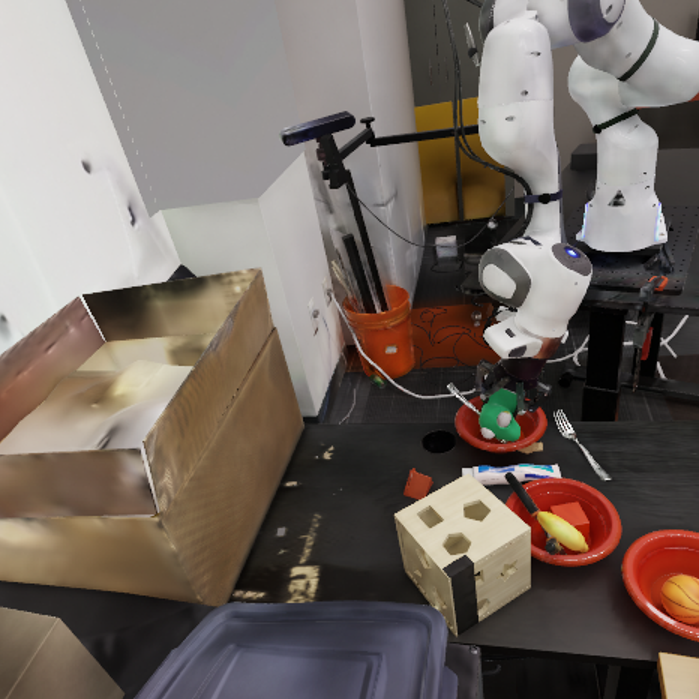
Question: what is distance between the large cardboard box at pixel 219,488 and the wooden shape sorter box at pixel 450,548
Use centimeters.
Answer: Around 39.7cm.

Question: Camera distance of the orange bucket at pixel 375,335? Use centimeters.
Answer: Around 254.2cm.

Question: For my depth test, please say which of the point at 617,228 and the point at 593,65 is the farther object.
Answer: The point at 617,228.

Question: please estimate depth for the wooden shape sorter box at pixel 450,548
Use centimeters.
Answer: Around 92.0cm.

